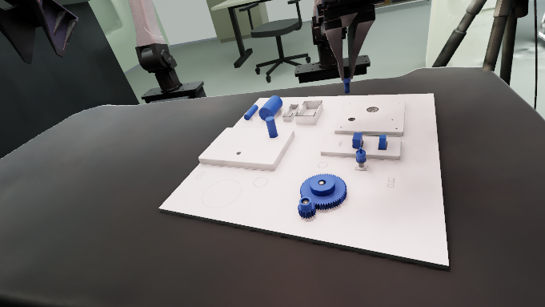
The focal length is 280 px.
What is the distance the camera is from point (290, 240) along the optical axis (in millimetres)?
342

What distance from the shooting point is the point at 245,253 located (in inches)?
13.35

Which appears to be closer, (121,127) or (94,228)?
(94,228)

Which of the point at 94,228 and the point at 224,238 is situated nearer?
the point at 224,238

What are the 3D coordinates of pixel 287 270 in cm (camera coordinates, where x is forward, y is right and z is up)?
(30.9, 1.7, -12.8)

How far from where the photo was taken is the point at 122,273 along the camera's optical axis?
1.151 feet

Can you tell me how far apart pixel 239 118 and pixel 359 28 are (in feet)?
1.169

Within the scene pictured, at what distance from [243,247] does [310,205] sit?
3.82 inches

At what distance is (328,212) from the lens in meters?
0.356

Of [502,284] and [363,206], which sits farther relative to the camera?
[363,206]

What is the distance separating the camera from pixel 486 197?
334 millimetres

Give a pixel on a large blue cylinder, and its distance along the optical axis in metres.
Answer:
(277, 102), 0.601 metres

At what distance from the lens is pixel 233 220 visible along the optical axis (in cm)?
38.0

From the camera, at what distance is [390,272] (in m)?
0.284

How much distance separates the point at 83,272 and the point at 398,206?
0.410 meters

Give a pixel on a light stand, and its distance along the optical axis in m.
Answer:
(517, 6), 0.587 m

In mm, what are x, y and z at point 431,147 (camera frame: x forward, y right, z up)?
(417, 236, 8)

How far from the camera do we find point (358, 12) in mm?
339

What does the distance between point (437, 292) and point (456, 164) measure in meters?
0.199
